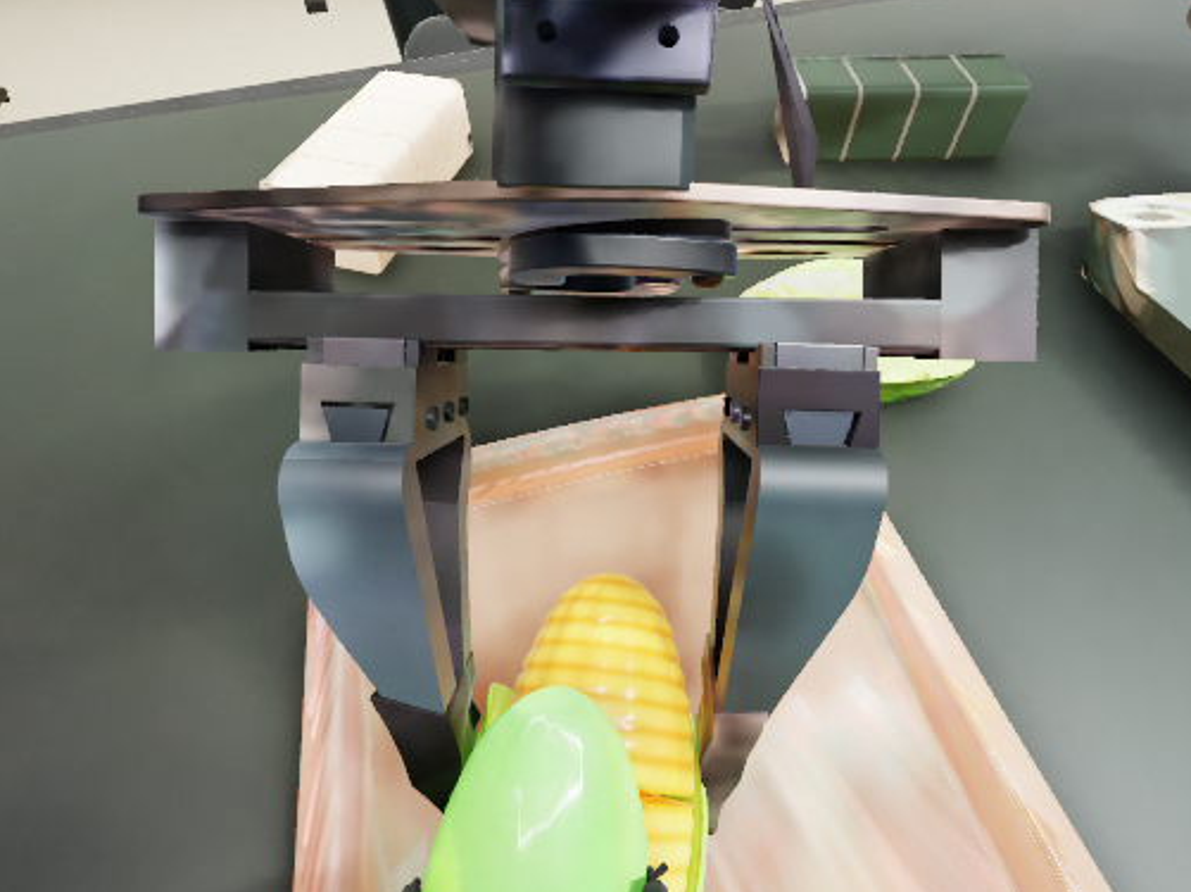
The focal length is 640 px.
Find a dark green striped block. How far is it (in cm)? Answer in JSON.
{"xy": [845, 117], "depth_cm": 27.7}
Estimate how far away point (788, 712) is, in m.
0.15
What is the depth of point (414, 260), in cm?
25.7
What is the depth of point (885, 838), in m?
0.13
